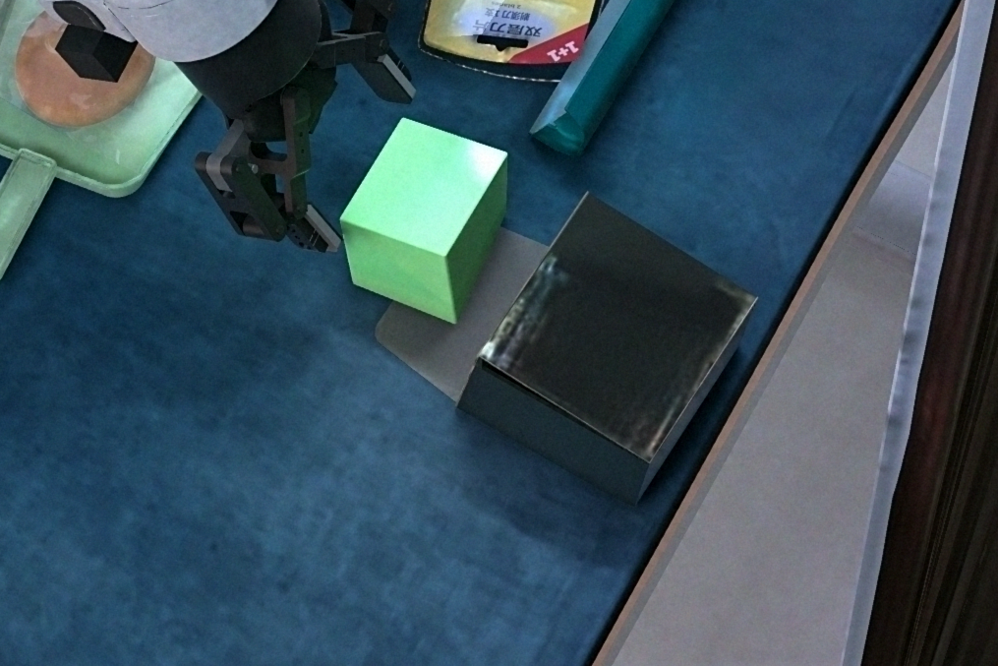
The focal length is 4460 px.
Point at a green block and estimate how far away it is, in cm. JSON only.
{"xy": [438, 258], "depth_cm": 227.7}
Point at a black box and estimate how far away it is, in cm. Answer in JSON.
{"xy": [636, 369], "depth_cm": 223.7}
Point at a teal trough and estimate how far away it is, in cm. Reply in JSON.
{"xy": [642, 9], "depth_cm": 235.0}
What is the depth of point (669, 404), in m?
2.233
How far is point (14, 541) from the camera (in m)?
2.302
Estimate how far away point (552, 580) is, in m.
2.285
